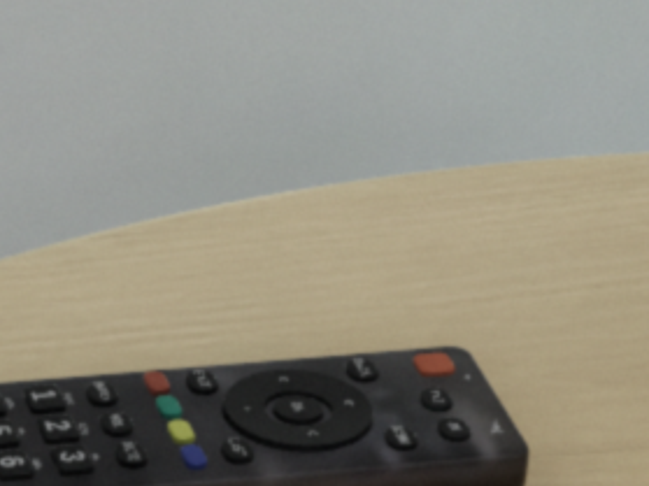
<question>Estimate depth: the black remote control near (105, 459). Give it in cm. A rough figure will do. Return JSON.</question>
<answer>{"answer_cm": 94}</answer>
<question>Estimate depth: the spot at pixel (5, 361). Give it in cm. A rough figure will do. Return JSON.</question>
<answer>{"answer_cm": 102}</answer>
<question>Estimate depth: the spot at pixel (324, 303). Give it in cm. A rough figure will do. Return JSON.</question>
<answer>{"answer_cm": 106}</answer>
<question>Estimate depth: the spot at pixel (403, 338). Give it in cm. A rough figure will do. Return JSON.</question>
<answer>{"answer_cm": 104}</answer>
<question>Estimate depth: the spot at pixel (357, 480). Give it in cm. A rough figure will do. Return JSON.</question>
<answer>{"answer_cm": 94}</answer>
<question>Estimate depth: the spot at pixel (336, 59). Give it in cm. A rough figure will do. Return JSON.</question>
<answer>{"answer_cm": 146}</answer>
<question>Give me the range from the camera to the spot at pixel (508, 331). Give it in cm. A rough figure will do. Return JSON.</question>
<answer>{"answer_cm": 105}</answer>
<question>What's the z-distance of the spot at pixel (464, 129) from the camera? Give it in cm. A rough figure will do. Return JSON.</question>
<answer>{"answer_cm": 149}</answer>
